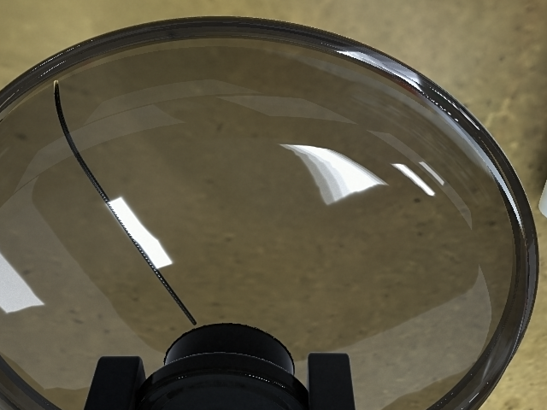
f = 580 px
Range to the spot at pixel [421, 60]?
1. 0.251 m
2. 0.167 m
2

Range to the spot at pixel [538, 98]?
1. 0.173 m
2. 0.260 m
1

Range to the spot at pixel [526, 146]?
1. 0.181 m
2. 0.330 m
1

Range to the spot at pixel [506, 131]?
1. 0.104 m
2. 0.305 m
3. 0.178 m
3

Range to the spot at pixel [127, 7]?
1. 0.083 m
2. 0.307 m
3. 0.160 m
3

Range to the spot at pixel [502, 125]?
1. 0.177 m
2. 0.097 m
1

